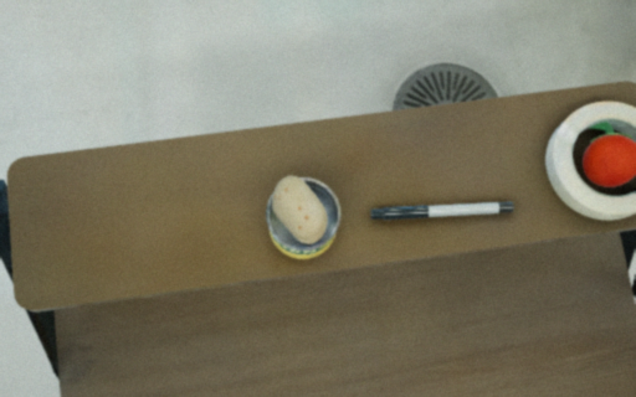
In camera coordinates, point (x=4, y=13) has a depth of 169.6 cm.
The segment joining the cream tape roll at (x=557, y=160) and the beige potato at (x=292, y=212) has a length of 26.5 cm.
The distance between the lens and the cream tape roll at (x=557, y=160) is 77.2 cm.
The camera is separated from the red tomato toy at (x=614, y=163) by 74.8 cm.
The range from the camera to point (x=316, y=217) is 69.0 cm.
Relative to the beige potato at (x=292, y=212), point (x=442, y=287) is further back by 20.7 cm.
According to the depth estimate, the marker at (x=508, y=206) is 77.4 cm from the camera.
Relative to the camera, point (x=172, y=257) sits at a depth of 76.5 cm.
